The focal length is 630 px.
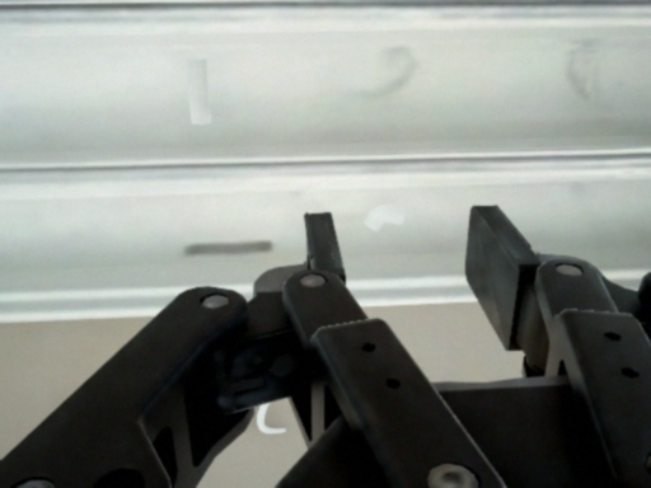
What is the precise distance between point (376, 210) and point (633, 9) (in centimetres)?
9.4

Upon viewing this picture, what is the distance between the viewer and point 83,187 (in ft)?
0.598

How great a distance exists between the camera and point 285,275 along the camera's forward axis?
13.4cm

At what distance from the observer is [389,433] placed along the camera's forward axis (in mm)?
76

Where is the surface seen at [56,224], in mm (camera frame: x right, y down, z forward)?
(-90, -7, 210)

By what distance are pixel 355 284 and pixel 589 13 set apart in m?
0.104

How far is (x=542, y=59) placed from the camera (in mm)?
199

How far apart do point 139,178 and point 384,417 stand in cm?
12.7

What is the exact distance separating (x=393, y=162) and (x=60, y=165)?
9.9 cm

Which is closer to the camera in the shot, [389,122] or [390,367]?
[390,367]

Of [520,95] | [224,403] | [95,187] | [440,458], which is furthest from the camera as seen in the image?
[520,95]

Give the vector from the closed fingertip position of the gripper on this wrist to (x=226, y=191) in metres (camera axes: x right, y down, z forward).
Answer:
(-0.049, -0.015, 0.017)

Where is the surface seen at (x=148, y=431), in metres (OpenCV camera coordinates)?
(-0.025, 0.027, 0.089)

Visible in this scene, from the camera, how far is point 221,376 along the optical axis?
0.114 meters

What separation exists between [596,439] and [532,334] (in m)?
0.051

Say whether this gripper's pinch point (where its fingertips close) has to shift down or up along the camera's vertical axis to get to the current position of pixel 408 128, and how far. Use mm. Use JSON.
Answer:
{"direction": "up", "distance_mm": 37}

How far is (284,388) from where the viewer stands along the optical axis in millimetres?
119

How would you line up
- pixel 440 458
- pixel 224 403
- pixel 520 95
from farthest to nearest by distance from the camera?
pixel 520 95 > pixel 224 403 > pixel 440 458

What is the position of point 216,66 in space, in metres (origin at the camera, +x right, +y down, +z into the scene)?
(-0.033, -0.054, 0.193)

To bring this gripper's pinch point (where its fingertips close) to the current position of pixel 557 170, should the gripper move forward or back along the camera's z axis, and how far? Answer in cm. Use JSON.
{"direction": "forward", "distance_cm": 2.3}

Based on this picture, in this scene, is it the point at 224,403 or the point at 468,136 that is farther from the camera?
the point at 468,136

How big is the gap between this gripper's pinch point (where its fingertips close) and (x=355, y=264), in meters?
0.050

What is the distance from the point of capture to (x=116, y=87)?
193 millimetres

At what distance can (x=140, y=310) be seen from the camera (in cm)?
20.0

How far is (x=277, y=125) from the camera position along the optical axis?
0.202 meters

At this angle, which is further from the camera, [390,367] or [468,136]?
[468,136]
